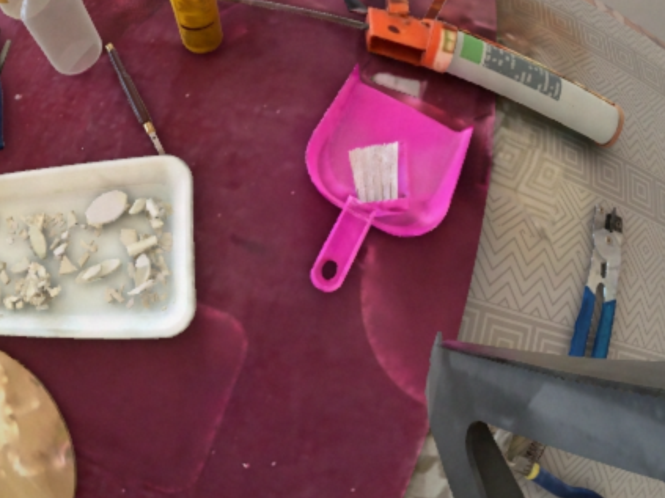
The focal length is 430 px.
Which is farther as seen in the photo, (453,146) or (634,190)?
(634,190)

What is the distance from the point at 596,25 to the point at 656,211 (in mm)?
292

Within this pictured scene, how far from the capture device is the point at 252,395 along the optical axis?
1.062ft

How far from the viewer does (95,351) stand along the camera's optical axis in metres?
0.311

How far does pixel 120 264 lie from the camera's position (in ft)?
1.060

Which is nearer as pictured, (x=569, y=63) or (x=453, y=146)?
(x=453, y=146)

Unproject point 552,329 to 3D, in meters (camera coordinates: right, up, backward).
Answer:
(0.216, -0.079, -0.376)

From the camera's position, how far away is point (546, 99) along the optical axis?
1.284 ft

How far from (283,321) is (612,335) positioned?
345 mm

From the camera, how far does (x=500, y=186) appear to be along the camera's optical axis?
402 mm

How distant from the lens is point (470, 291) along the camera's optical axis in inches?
14.64

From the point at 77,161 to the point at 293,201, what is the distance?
0.210 m

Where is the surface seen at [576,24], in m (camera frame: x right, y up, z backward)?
(0.366, 0.313, -0.491)

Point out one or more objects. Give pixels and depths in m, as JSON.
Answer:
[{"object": "blue handled silver pliers", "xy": [604, 253], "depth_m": 0.395}, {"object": "pink dustpan", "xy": [426, 164], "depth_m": 0.390}, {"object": "orange caulk gun", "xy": [390, 38], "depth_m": 0.389}]

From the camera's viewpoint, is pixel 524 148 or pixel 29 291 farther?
pixel 524 148

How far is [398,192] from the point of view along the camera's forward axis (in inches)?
14.92

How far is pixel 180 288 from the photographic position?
0.320 metres

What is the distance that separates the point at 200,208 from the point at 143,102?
12.8 centimetres
